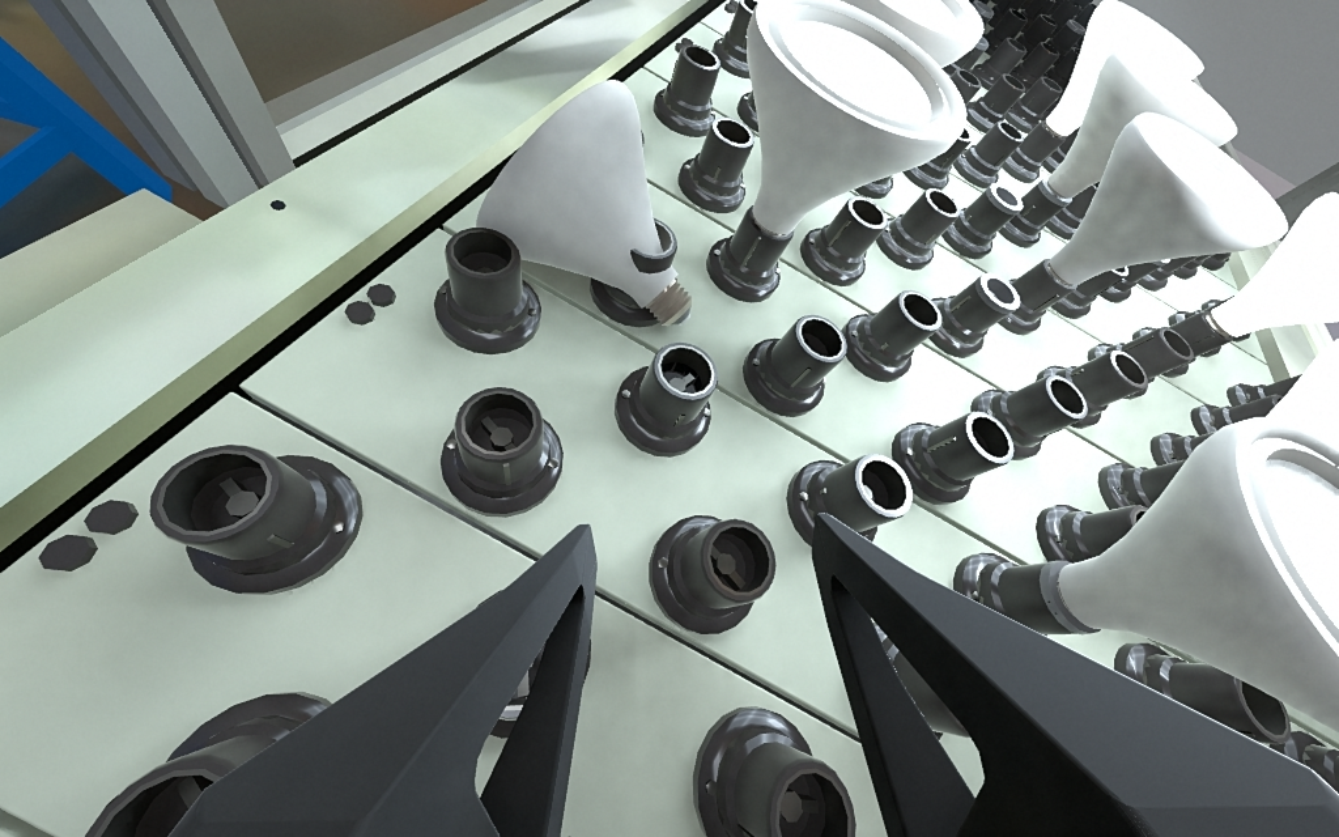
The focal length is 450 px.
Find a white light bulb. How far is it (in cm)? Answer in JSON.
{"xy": [1164, 186], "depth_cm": 28.5}
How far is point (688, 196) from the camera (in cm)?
37.0
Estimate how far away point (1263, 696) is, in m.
0.252
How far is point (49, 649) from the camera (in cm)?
16.3
